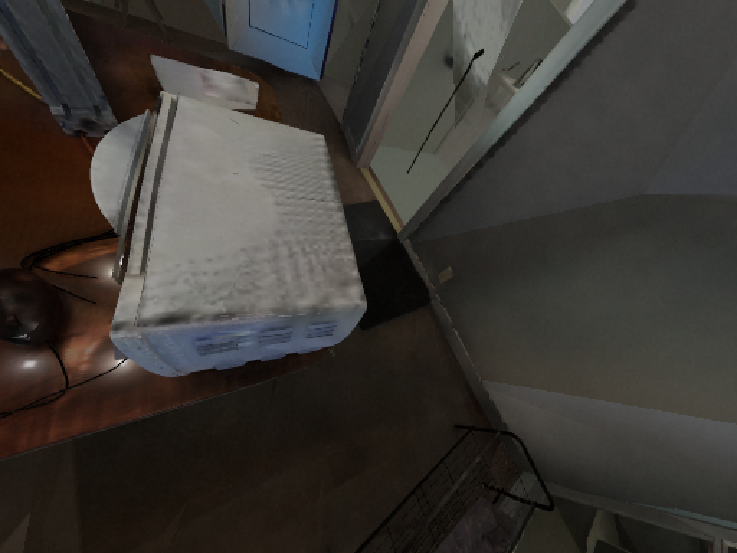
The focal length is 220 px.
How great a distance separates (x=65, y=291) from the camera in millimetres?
315

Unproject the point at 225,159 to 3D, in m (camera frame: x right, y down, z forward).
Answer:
(-0.190, -0.156, 0.294)

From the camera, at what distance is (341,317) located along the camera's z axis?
273 mm

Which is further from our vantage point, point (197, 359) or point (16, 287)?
point (16, 287)

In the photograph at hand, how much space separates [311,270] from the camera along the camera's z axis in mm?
268

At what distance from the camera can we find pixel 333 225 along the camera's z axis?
1.038ft

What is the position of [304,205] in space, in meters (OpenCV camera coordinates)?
(-0.090, -0.100, 0.312)

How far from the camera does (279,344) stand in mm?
282

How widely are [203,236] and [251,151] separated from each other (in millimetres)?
161

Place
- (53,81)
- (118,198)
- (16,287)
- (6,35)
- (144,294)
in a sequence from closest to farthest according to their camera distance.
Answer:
(144,294) → (118,198) → (16,287) → (6,35) → (53,81)

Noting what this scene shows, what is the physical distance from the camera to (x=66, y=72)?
1.222ft

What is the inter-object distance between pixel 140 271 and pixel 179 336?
6.6 centimetres

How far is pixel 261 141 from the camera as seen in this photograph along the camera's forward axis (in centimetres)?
33.6

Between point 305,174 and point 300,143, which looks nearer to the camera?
point 305,174

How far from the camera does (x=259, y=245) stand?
255 mm

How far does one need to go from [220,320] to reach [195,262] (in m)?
0.065

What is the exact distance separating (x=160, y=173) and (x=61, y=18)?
1.162 ft
